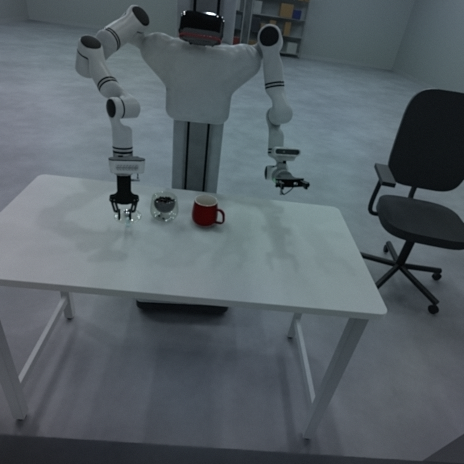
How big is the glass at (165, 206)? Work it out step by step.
Real span ≈ 9.6 cm
Edge pixels: (150, 206), (178, 206)
Span in the image = 178 - 150 = 28 px
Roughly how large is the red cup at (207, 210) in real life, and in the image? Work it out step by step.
Real span ≈ 10.9 cm
Edge pixels: (191, 210), (223, 210)
Span in the image = 223 - 191 = 32 px
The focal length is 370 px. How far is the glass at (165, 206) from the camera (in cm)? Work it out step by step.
Depth = focal length * real span / span in the image = 370 * 9.6 / 28 = 126.9 cm
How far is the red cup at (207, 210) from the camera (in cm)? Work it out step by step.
Depth = focal length * real span / span in the image = 370 * 10.9 / 32 = 126.0 cm
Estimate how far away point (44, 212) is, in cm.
121.7
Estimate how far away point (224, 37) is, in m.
1.342
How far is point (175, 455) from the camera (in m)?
1.338
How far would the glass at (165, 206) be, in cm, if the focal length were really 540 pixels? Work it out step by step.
Depth = focal length * real span / span in the image = 540 * 9.6 / 28 = 185.1 cm
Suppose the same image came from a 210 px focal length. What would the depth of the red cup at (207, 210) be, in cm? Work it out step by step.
Depth = focal length * real span / span in the image = 210 * 10.9 / 32 = 71.5 cm
